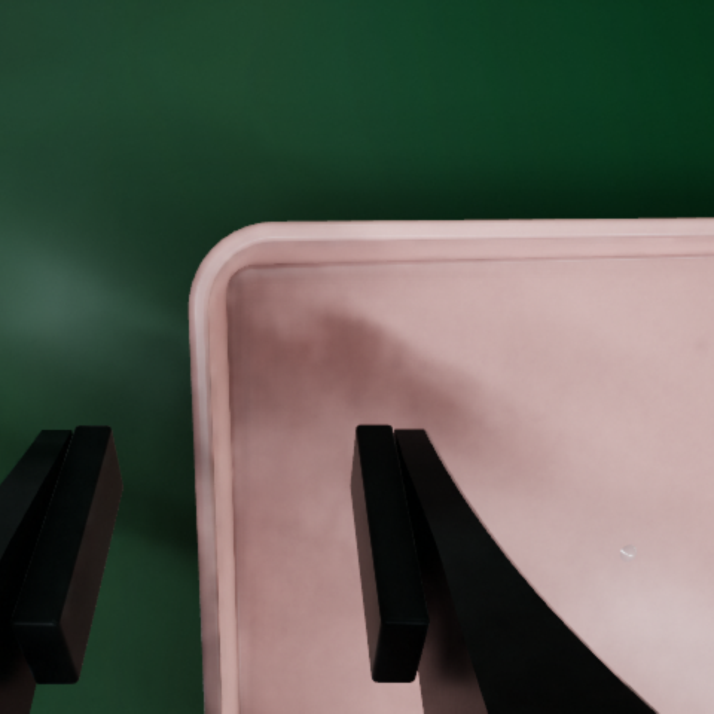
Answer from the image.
**Question:** What direction, left or right, puts the gripper in line with the spot at pixel (348, 308)?
**Answer:** Right!

**Question:** What direction, left or right, puts the gripper in line with the spot at pixel (348, 494)?
**Answer:** Right!

**Question:** How far ahead of your fingertips is the spot at pixel (348, 308), counting only the way the gripper faces? In cm, please.
**Answer:** 7.3 centimeters ahead.

**Question:** What's the approach distance from the fingertips to the spot at pixel (348, 494)? In cm, please.
**Answer:** Estimated 4.4 centimeters.

